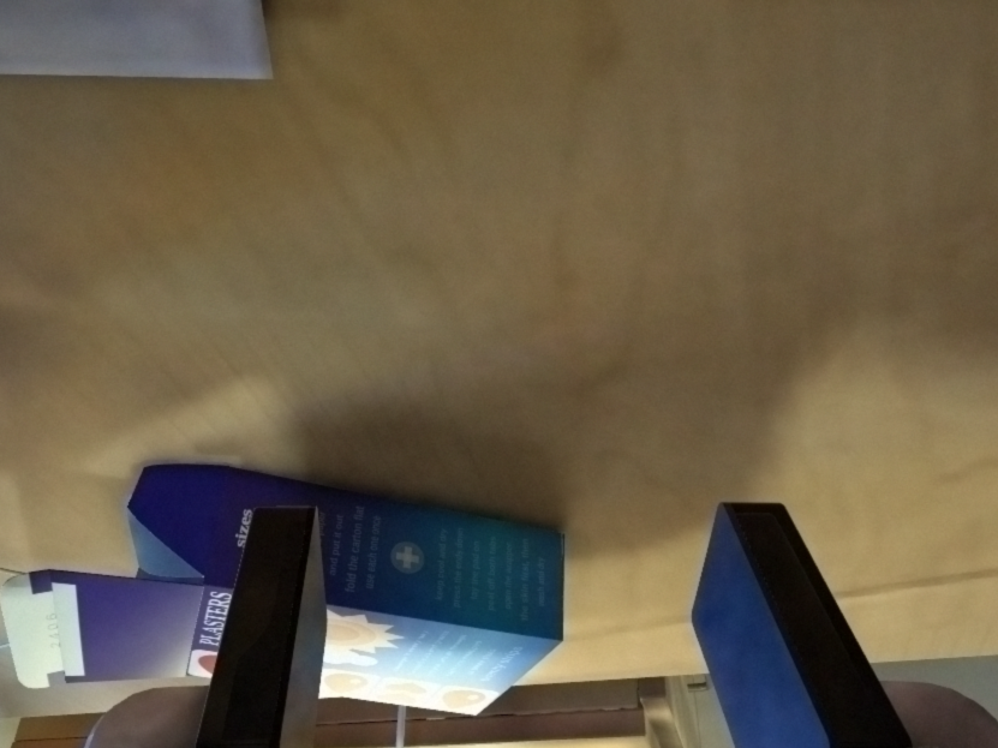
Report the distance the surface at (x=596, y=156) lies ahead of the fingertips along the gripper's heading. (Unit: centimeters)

5.8

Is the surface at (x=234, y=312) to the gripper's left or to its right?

left

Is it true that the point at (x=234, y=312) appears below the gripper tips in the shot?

no

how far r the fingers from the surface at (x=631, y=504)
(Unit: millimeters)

128

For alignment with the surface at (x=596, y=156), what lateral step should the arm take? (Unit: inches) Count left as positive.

-0.7

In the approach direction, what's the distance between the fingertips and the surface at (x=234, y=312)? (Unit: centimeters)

7.7

